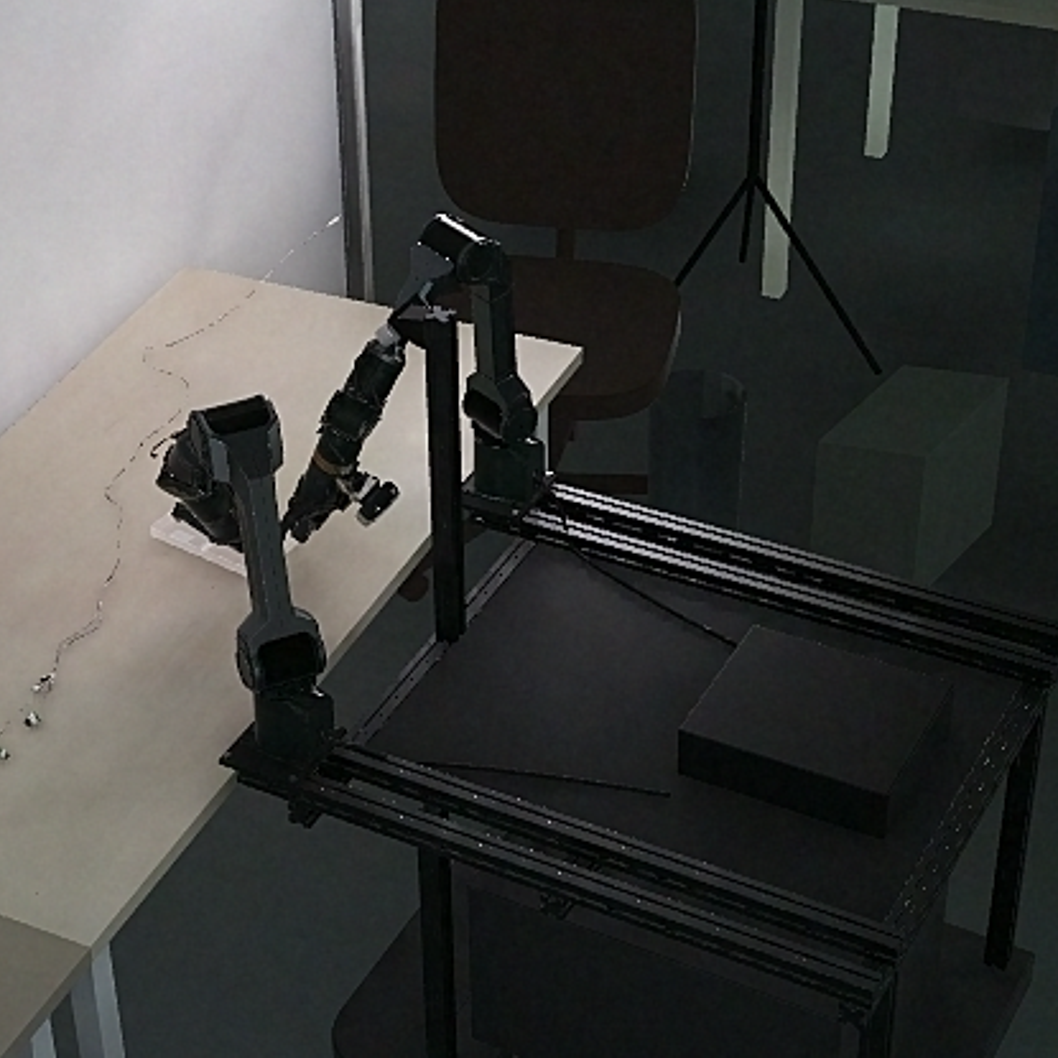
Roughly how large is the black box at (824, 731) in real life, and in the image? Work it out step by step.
Actual size ≈ 27.4 cm
Edges: (703, 694), (928, 764)
Size in pixels = √((928 − 703)² + (764 − 694)²) = 236 px
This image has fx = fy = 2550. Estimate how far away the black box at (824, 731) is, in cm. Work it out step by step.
Distance = focal length × actual size / size in pixels = 2550 × 27.4 / 236 = 296.1 cm
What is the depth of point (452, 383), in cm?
311.7
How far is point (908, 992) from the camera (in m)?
3.306
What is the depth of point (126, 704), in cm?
326.5
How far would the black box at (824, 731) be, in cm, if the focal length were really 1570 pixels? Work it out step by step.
Distance = focal length × actual size / size in pixels = 1570 × 27.4 / 236 = 182.3 cm
